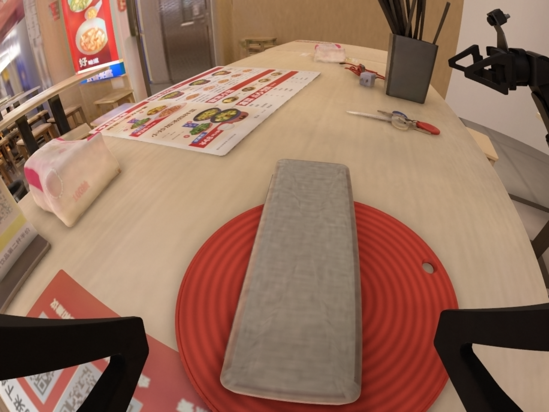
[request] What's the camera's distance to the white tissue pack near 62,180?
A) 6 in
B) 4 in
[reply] A) 6 in
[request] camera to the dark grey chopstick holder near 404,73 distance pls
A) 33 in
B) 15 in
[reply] B) 15 in
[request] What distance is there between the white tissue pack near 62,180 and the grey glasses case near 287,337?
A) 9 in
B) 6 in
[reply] A) 9 in
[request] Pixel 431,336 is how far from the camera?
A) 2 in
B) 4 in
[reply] B) 4 in
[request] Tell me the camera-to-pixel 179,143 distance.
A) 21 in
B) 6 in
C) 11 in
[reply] C) 11 in
